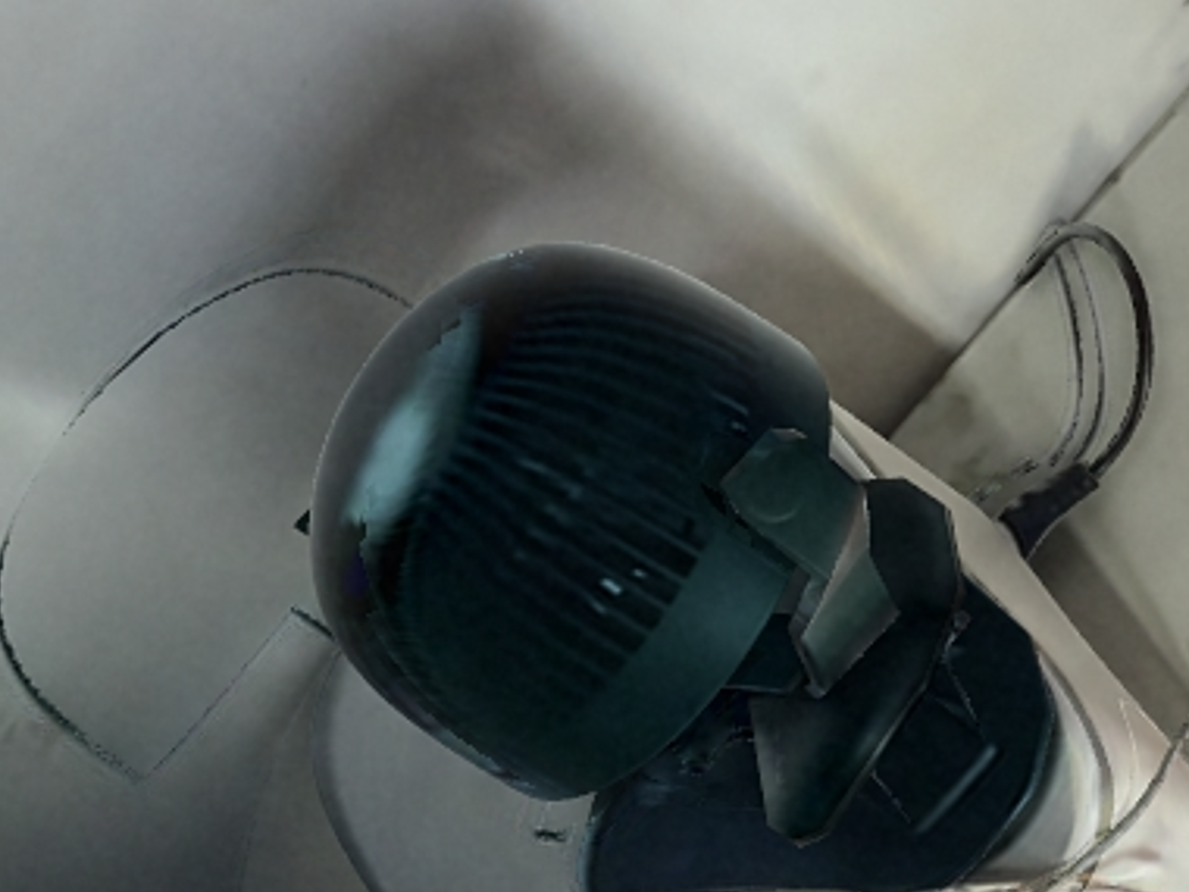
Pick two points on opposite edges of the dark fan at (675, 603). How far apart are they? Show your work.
Physical size ~ 12.1 cm
Endpoints: (478, 766), (841, 468)
Size in the image = sqrt((841 - 478)**2 + (766 - 468)**2) = 470 px
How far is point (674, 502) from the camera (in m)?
0.449
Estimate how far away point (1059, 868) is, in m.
0.550
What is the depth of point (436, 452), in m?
0.449
